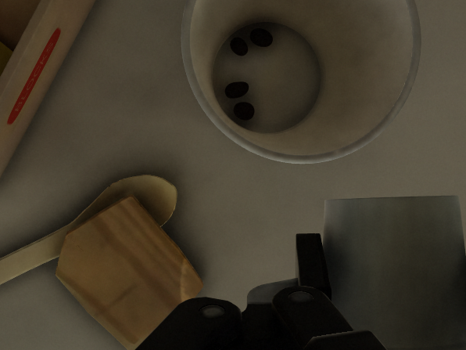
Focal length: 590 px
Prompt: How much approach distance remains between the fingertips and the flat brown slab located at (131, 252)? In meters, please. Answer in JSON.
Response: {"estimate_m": 0.129}

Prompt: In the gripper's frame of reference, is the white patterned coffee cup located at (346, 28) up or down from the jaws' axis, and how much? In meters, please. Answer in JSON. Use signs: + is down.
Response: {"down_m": -0.062}

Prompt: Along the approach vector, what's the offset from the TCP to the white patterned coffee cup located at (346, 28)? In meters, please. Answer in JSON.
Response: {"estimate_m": 0.127}

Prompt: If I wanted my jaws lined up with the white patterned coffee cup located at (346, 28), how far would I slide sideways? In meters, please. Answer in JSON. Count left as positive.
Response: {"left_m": 0.001}

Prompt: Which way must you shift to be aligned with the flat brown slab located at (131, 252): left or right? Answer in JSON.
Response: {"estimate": "left"}

